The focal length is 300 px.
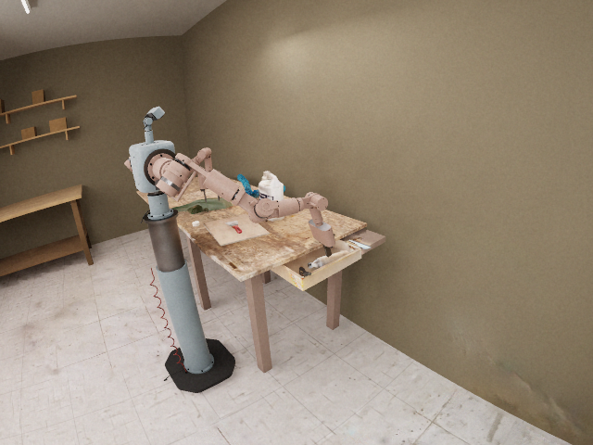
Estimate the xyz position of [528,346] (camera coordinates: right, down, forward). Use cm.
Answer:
(120.0, 63.9, 115.6)

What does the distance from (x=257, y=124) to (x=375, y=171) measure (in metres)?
1.331

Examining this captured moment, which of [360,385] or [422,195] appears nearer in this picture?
[422,195]

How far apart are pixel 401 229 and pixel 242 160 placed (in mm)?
1863

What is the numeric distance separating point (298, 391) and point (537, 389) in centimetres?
142.5

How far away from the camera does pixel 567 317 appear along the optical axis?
972 millimetres

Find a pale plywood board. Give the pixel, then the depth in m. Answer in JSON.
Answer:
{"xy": [247, 227], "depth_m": 1.774}

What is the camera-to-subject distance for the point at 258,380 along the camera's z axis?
174.8 centimetres

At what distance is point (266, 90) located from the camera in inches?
93.41

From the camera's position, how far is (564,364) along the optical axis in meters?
0.983

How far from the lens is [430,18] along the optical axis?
1161 mm

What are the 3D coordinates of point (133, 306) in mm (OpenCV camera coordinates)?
(-1491, 769, 2440)

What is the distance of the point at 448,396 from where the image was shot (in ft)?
4.911

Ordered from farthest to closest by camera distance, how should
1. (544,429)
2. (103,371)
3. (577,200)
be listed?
(103,371), (544,429), (577,200)

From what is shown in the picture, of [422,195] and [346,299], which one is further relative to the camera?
[346,299]

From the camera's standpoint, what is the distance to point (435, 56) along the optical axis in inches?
48.24

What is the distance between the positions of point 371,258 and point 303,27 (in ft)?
5.490

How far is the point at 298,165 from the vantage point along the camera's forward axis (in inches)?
90.56
